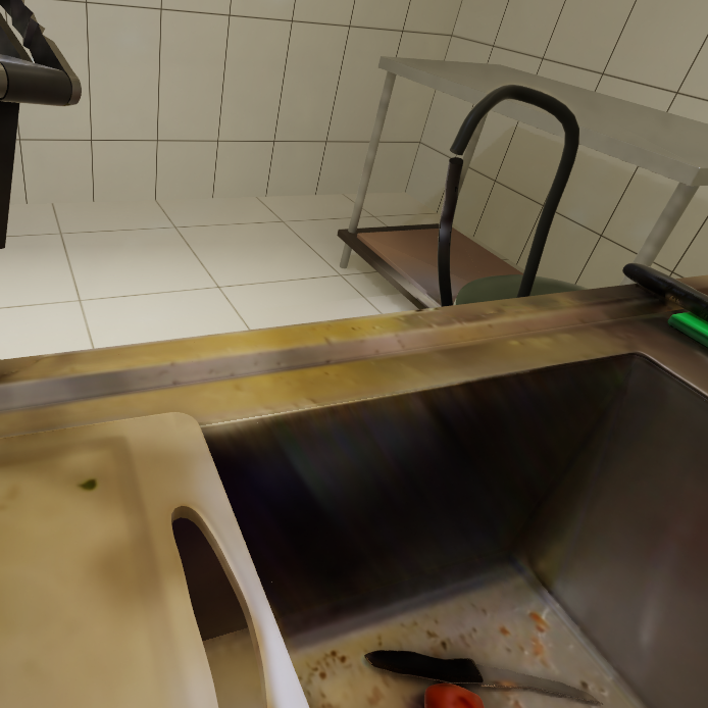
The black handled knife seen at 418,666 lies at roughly 57cm from the camera.
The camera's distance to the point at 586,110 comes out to 177cm.
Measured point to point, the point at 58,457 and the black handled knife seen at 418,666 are 43cm apart.
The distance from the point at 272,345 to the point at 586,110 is 167cm.
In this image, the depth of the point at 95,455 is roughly 29cm.
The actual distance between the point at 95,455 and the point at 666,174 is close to 145cm.
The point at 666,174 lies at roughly 141cm from the camera.
